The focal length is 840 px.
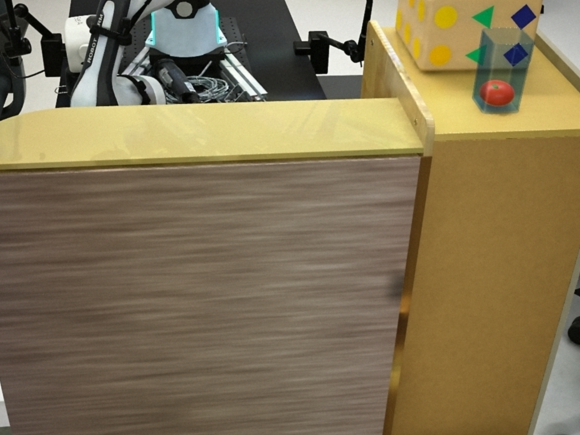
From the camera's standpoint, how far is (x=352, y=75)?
3.110m

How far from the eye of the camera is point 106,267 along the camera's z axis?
1185mm

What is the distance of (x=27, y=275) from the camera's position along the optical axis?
1.175m

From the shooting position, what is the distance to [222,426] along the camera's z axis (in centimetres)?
140.1

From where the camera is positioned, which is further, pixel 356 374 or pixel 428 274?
pixel 356 374

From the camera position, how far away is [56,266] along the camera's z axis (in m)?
1.173

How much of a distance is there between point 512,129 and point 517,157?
0.044 meters

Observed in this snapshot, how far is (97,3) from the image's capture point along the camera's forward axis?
233.5 centimetres

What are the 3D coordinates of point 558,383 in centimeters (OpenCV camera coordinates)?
(69.1, 42.8, 216.8)

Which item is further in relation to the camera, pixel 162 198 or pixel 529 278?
pixel 529 278

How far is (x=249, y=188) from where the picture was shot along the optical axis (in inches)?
45.04

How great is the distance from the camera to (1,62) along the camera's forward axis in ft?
7.981

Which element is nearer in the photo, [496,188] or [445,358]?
[496,188]

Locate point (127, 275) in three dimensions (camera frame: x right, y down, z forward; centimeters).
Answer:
(-23.1, 8.2, 119.8)

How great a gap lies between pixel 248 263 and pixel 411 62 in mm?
421

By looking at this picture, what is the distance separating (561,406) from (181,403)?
1146 mm

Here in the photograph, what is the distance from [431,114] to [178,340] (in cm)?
50.6
